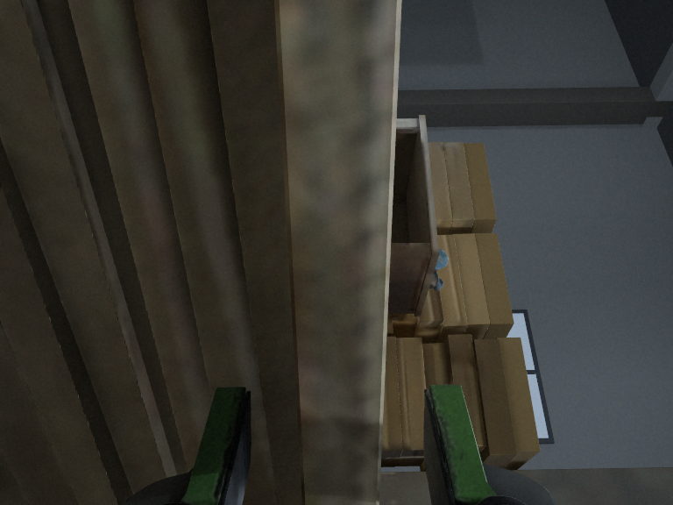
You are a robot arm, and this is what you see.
Q1. Is distance camera to the board at (x=354, y=85) smaller than 20 centimeters?
A1. Yes.

Q2. Which one is farther, camera-wise: the spot at pixel (x=31, y=201) or the spot at pixel (x=179, y=421)?
A2. The spot at pixel (x=179, y=421).

Q3. In this image, which is closer: the spot at pixel (x=371, y=414) or the spot at pixel (x=316, y=151)?
A3. The spot at pixel (x=316, y=151).

Q4. Distance of the spot at pixel (x=515, y=350) from the lens?
A4. 181.5 centimeters.

Q5. What's the distance to the spot at pixel (x=248, y=260) from the camera position?
A5. 17.1 centimeters.

Q6. Camera-to-spot at pixel (x=203, y=299) range?
A6. 19.2 centimeters.

Q7. How much is the distance from the spot at pixel (x=316, y=151) to the spot at pixel (x=179, y=421)?
A7. 17.0 centimeters.

Q8. What distance is there between the board at (x=354, y=85) and the spot at pixel (x=31, y=201)?
A8. 13.2 centimeters.

